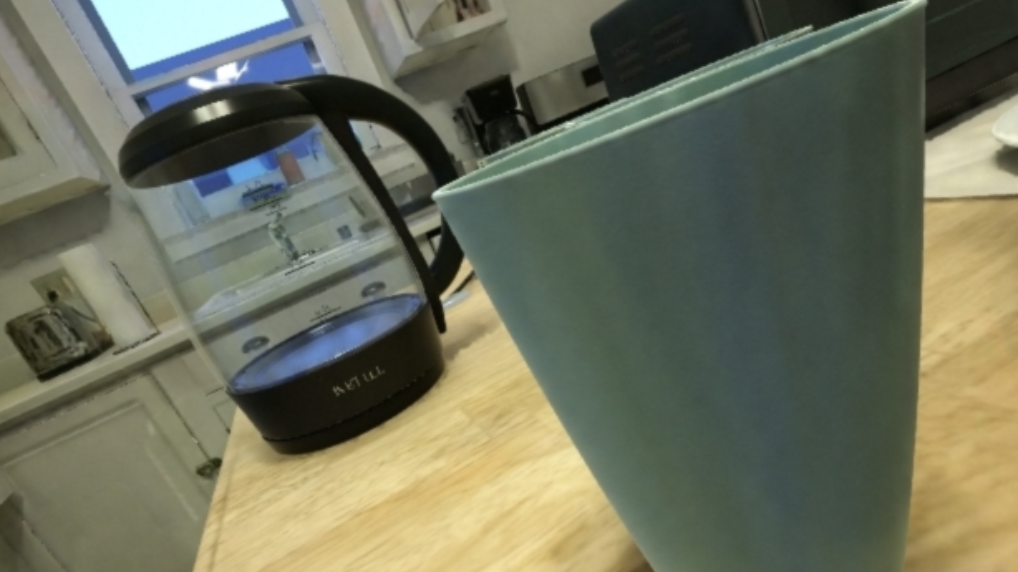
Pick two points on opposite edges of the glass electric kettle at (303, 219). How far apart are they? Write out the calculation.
Real span ≈ 20.1 cm
Opposite edges: (226, 86), (402, 388)
Span in pixels = √((402 - 226)² + (388 - 86)²) = 350 px
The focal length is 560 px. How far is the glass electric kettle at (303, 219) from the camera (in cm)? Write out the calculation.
Distance = focal length × real span / span in pixels = 560 × 20.1 / 350 = 32.2 cm
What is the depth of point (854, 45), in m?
0.07
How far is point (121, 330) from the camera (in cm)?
152.4
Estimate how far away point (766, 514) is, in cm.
10.0
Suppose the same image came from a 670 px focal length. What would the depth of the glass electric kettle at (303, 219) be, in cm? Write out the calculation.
Distance = focal length × real span / span in pixels = 670 × 20.1 / 350 = 38.5 cm
